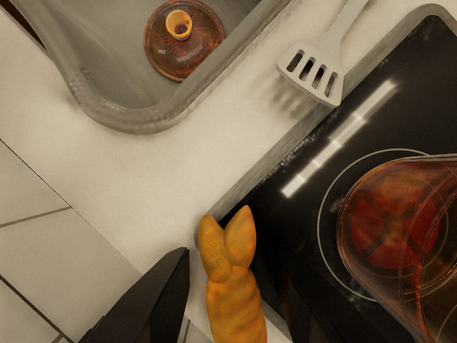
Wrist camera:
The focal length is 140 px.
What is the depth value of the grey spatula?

Somewhere near 7.9cm.

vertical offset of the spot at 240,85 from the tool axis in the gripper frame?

Move 10.4cm up.

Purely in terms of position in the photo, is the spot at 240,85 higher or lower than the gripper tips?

The spot at 240,85 is higher in the photo.

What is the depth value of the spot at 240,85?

Somewhere near 8.3cm.

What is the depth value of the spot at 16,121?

Somewhere near 8.3cm.

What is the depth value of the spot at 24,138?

Somewhere near 8.3cm.

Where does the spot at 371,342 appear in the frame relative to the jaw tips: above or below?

In the frame, the spot at 371,342 is below the jaw tips.

